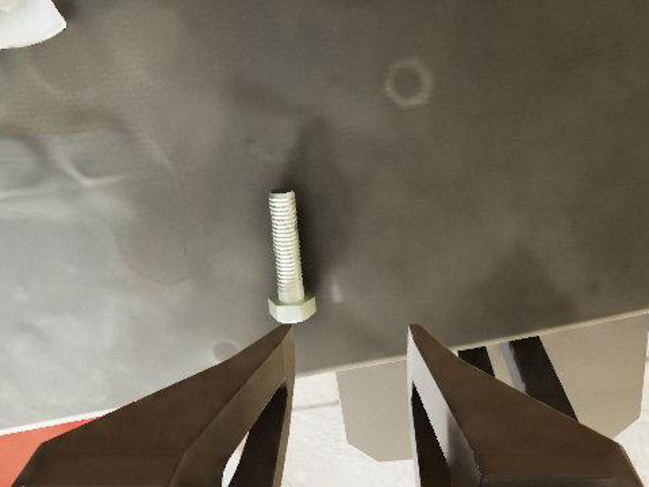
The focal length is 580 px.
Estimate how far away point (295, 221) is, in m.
0.186
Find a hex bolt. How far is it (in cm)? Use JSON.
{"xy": [283, 221], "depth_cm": 18.3}
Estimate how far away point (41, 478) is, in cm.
6.6
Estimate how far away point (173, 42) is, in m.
0.170
